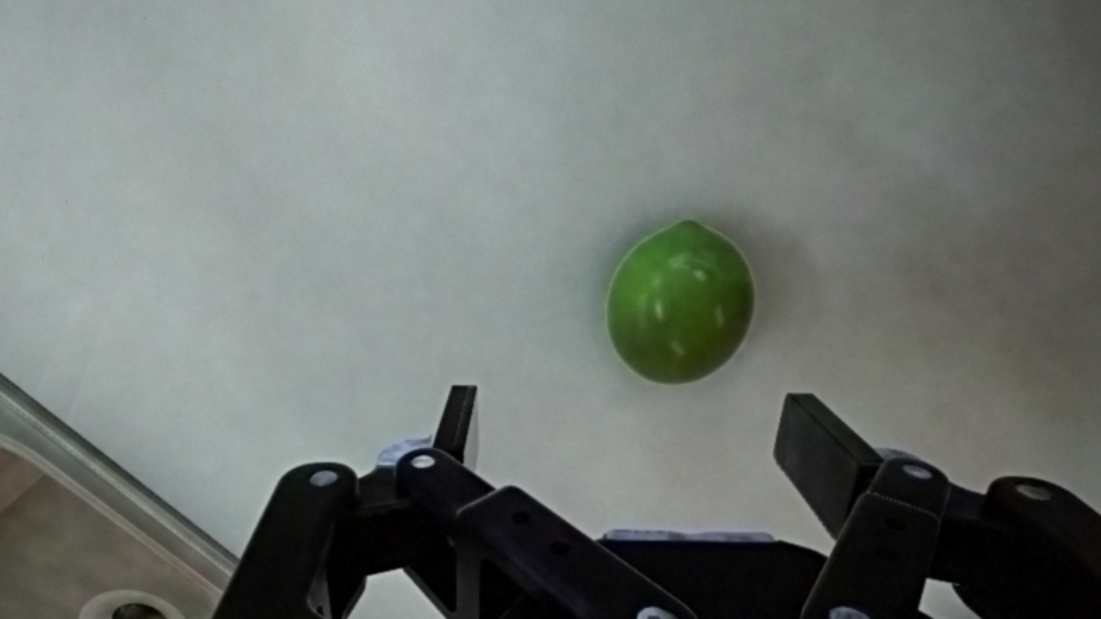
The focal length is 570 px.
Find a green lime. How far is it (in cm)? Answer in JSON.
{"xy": [701, 279], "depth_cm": 20.1}
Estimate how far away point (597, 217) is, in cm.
24.2
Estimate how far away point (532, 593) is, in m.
0.082
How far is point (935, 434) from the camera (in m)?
0.291
